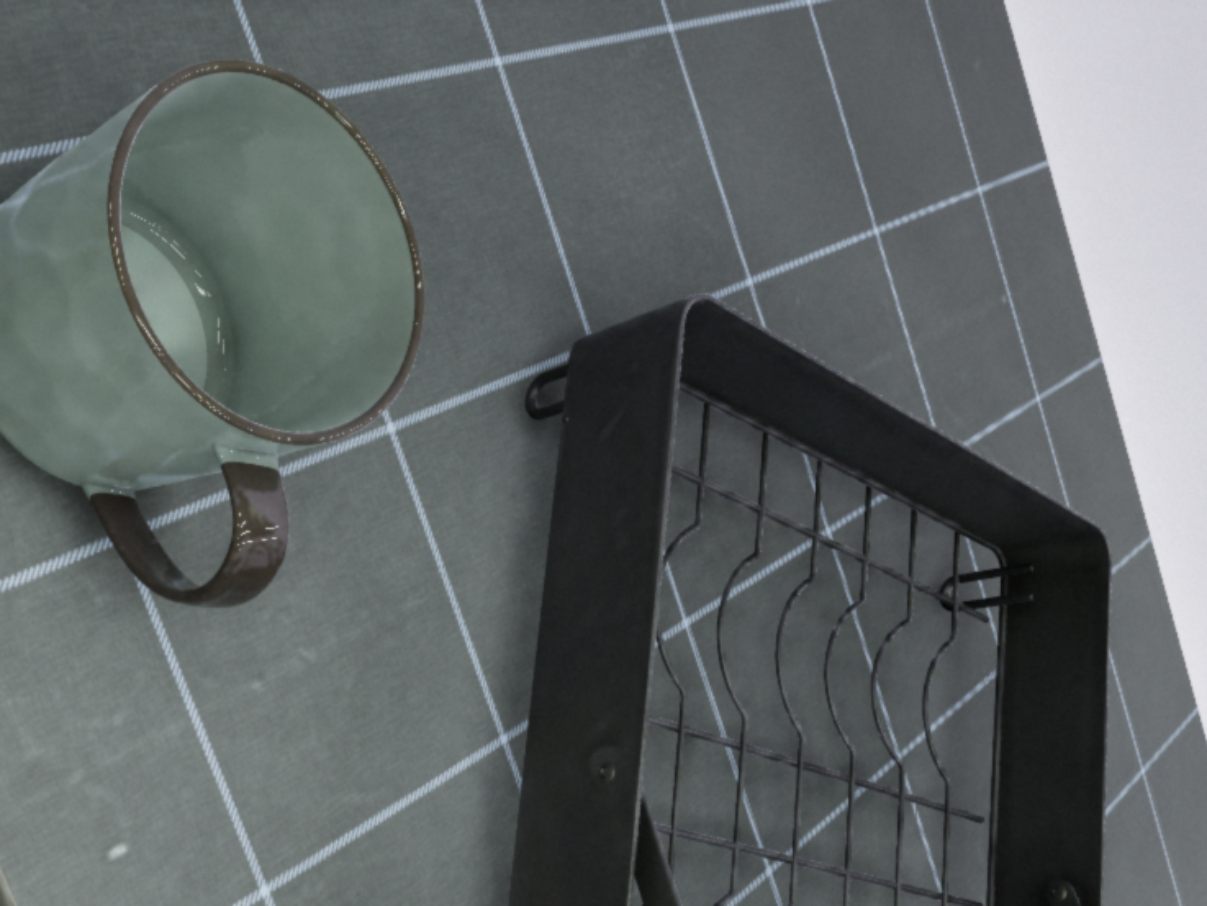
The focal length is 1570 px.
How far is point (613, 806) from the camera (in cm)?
46.0
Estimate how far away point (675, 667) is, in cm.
58.4
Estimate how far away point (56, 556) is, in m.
0.416
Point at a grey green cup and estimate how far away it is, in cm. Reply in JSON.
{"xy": [126, 356], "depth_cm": 34.5}
